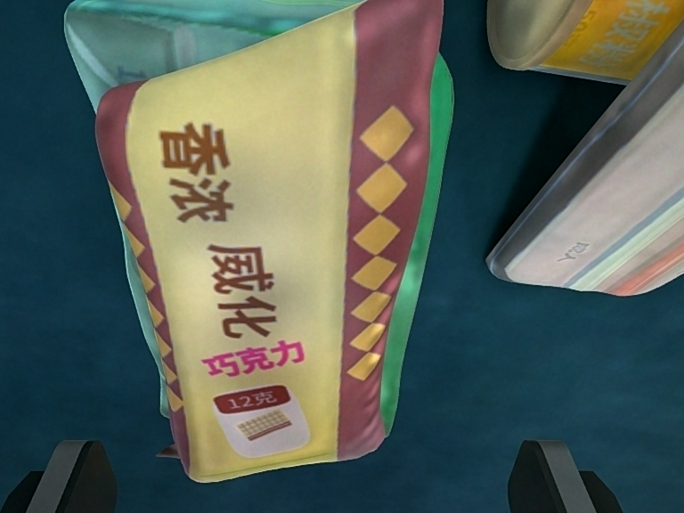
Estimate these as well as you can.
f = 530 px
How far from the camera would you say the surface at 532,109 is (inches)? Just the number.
6.7
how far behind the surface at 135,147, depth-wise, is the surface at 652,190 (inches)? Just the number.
1.6
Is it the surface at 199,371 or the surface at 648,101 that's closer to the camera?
surface at 648,101
